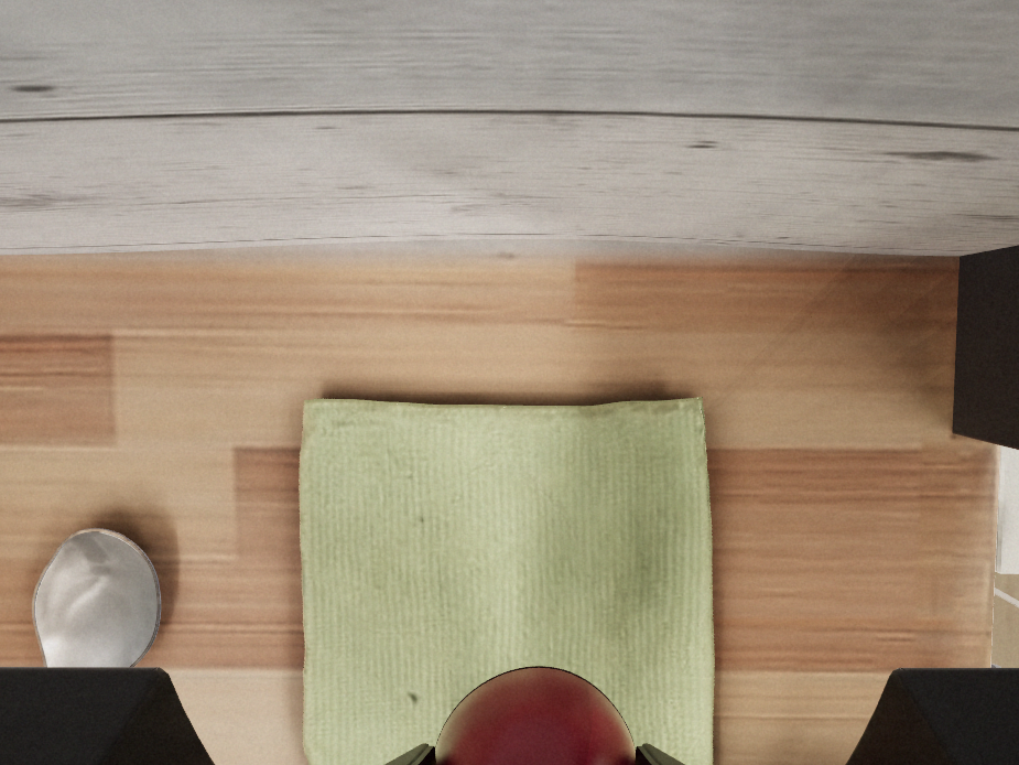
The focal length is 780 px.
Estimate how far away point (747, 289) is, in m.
0.205
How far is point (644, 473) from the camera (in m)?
0.196
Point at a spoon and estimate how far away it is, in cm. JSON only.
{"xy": [83, 613], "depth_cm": 20.8}
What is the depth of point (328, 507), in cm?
20.0
